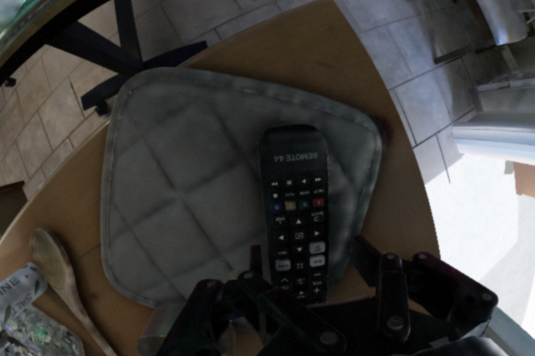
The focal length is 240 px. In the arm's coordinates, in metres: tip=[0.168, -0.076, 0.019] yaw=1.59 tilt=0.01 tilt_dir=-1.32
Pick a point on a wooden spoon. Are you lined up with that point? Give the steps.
Wooden spoon: pixel (58, 260)
Going straight down, the gripper lands at: (302, 243)
Offset right in the picture: about -0.243 m
Offset up in the picture: about -0.016 m
Picture right, in the arm's axes = (cos(yaw), sin(yaw)) = (cos(1.59), sin(1.59)) = (-0.019, 1.000)
Picture up, in the arm's axes = (-sin(yaw), cos(yaw)) = (-1.000, -0.019)
Move = offset right * picture right + offset up * picture up = -0.243 * (-0.019, 1.000) + (-0.016) * (-1.000, -0.019) = (0.021, -0.243) m
Target = tip + move = (0.168, -0.076) + (0.021, -0.243) = (0.189, -0.319) m
Distance to move = sqrt(0.021^2 + (-0.243)^2) = 0.244 m
Lined up (within 0.02 m)? 0.244 >= 0.02, so no
